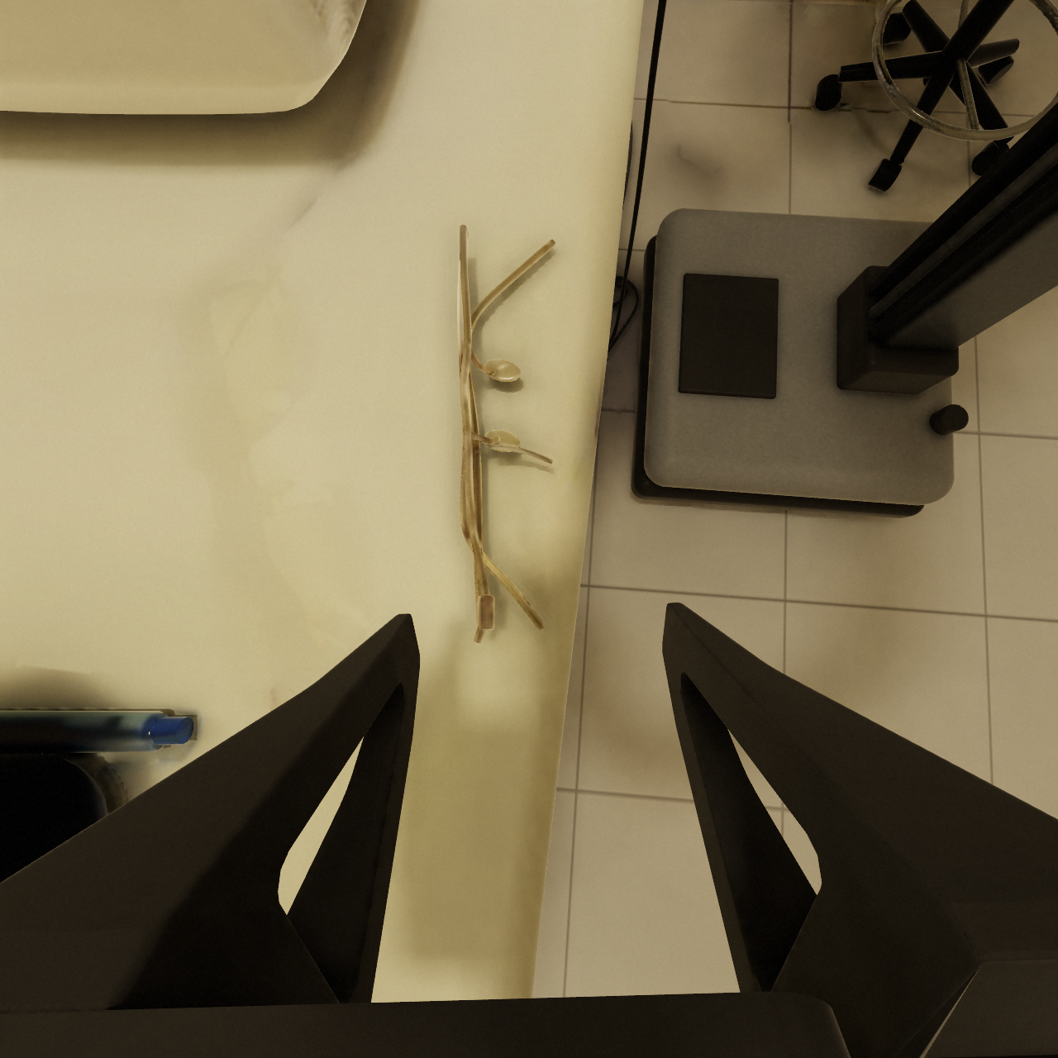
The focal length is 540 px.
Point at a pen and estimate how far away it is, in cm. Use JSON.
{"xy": [21, 732], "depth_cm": 15.8}
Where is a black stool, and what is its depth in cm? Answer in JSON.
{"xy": [960, 52], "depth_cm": 95.2}
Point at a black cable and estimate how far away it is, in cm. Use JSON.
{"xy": [658, 36], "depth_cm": 46.9}
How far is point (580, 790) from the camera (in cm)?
93.5
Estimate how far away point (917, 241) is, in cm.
65.9
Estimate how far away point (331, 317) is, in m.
0.184
